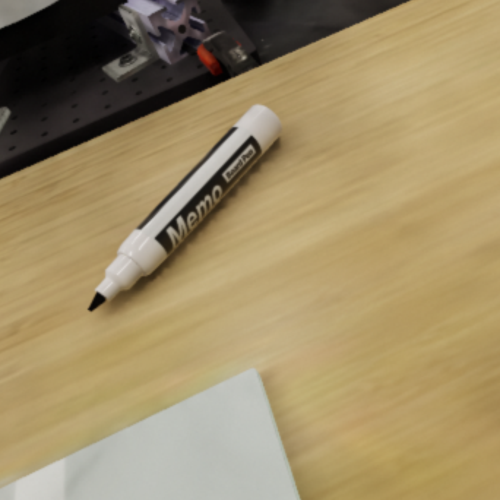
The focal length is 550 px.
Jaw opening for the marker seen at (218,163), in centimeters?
1.7
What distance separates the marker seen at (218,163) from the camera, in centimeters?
23.2
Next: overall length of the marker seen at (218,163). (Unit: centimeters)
11.4
